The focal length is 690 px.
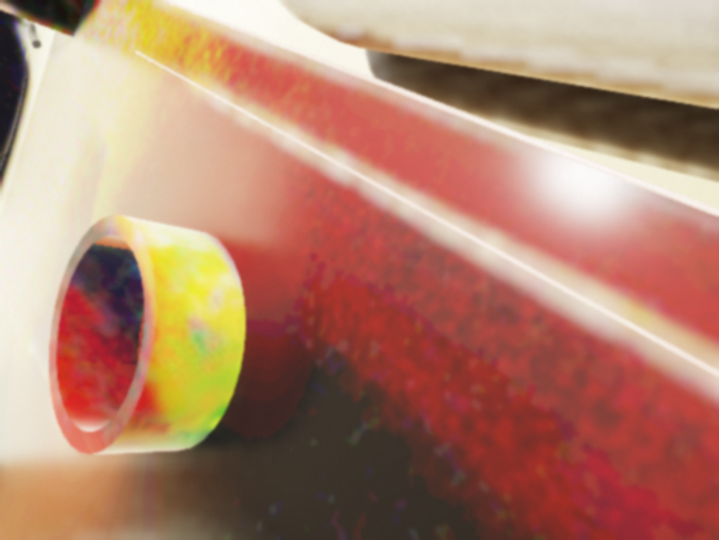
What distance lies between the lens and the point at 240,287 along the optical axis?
0.852ft

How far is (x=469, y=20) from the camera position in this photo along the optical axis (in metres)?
0.19

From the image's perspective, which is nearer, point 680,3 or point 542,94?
point 680,3

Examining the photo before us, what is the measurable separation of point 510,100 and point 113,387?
0.661 feet

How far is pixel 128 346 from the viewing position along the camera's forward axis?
0.31m

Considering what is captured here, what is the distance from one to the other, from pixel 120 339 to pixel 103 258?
0.135 ft

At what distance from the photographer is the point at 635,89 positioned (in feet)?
0.59

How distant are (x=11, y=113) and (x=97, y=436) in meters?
0.93

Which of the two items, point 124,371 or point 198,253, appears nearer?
point 198,253

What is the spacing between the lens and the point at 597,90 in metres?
0.23

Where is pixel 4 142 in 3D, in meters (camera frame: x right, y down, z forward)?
(-0.534, -0.191, 1.038)

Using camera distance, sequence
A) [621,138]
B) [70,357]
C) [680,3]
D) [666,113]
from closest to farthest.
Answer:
1. [680,3]
2. [666,113]
3. [621,138]
4. [70,357]

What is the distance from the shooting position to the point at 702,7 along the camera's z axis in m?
0.14

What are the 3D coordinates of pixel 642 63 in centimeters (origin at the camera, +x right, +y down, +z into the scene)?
(6.5, -4.8, 15.9)

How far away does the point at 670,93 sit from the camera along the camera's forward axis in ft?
0.56

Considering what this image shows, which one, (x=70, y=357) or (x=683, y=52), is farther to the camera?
(x=70, y=357)

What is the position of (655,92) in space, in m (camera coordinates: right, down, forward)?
(0.075, -0.045, 0.175)

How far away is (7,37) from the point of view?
100.9cm

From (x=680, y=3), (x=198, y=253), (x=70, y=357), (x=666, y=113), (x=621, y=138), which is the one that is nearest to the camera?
(x=680, y=3)

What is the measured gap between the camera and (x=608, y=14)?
153 millimetres

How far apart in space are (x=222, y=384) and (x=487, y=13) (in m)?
0.15

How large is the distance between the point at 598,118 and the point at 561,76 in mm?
48

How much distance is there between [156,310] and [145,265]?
19 mm
